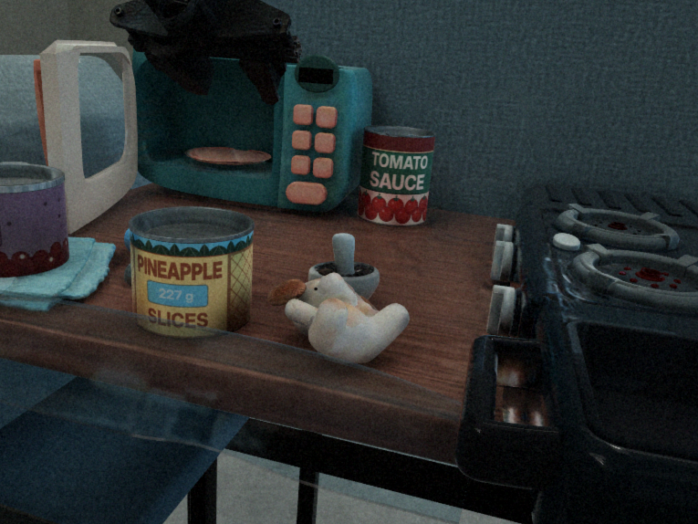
How far into the scene is the spot at (658,445), counting from the camera?
Options: 195 mm | 98 mm
195 mm
From the camera, how far is the spot at (689,286)?
Options: 610 mm | 348 mm
348 mm
What distance separates the plate seen at (237,156) from the camera?
Options: 647 mm | 395 mm | 242 mm
647 mm
